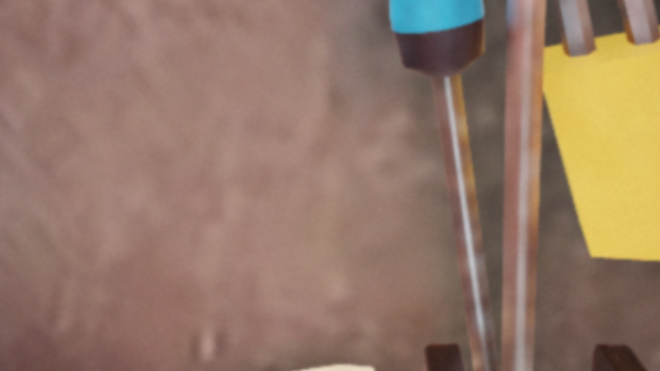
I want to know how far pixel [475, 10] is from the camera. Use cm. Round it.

approx. 15 cm

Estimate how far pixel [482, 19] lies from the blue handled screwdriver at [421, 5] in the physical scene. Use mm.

approx. 12 mm

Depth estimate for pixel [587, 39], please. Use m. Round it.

approx. 0.15 m

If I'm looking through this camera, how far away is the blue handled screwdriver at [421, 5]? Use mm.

approx. 146 mm

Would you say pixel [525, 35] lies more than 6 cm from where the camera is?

yes

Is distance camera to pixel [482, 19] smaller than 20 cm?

yes

